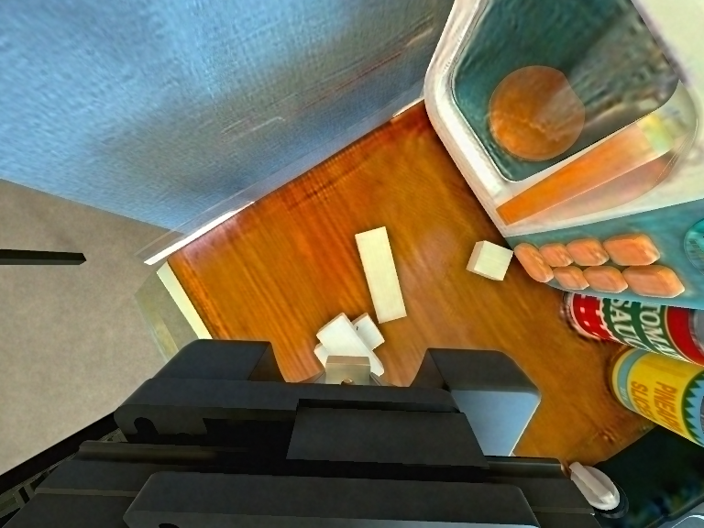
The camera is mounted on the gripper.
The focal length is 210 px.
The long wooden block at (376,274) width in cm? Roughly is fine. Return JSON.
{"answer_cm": 3}
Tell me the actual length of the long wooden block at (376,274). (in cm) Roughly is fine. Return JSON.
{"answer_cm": 9}
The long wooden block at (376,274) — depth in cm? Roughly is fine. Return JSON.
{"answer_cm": 20}
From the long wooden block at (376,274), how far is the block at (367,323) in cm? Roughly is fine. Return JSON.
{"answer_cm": 5}
